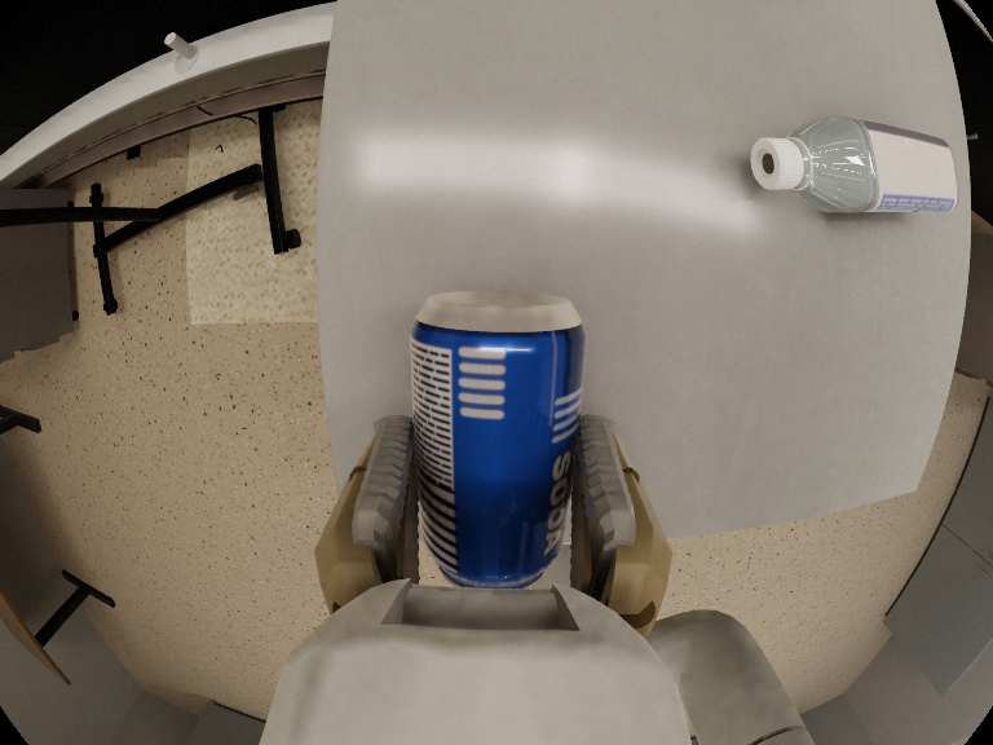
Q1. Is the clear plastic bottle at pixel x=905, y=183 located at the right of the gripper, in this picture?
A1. yes

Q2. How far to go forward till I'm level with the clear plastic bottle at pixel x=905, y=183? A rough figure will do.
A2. Estimated 2 cm.

